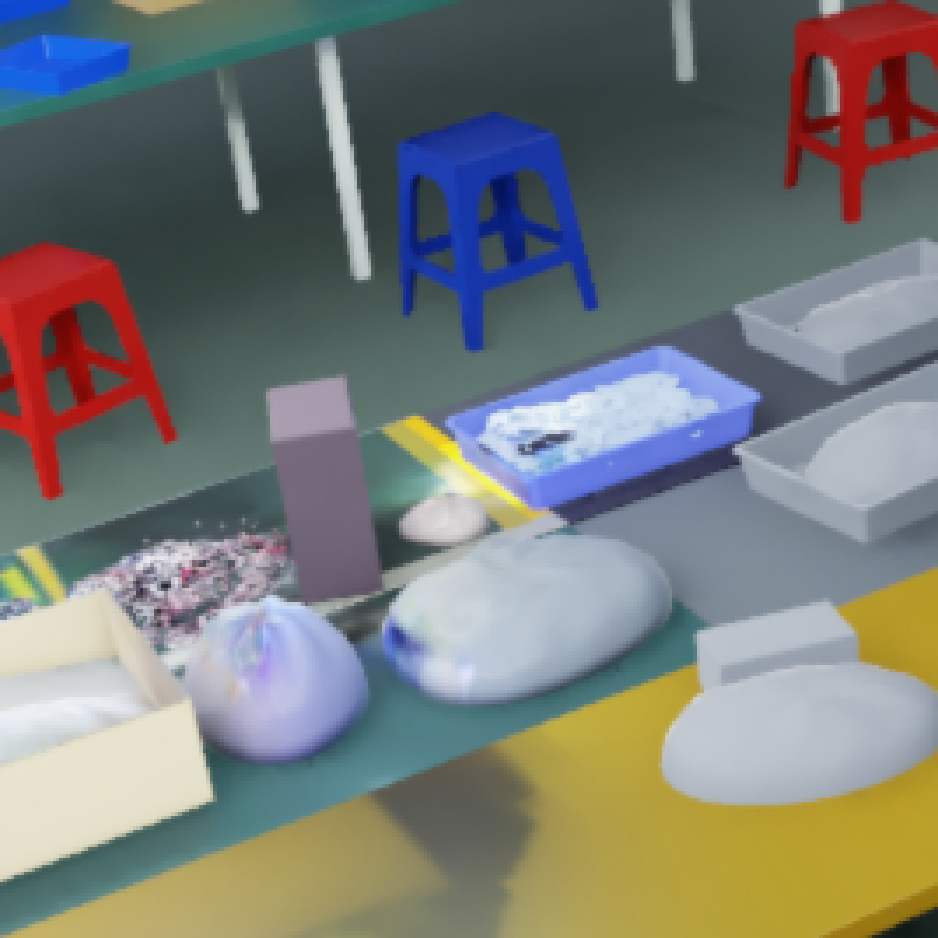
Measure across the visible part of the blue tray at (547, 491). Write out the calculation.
True span ~ 36.2 cm
Edges: (480, 469), (733, 381)
Span in the image = sqrt((733 - 480)**2 + (469 - 381)**2) = 268 px
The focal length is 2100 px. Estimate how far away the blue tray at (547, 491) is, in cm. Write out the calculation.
Depth = focal length * true span / span in the image = 2100 * 36.2 / 268 = 283.7 cm
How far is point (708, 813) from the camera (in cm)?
205.3
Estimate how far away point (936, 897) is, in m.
1.914
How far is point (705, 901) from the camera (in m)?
1.936
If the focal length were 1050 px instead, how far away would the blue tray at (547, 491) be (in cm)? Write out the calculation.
Depth = focal length * true span / span in the image = 1050 * 36.2 / 268 = 141.8 cm
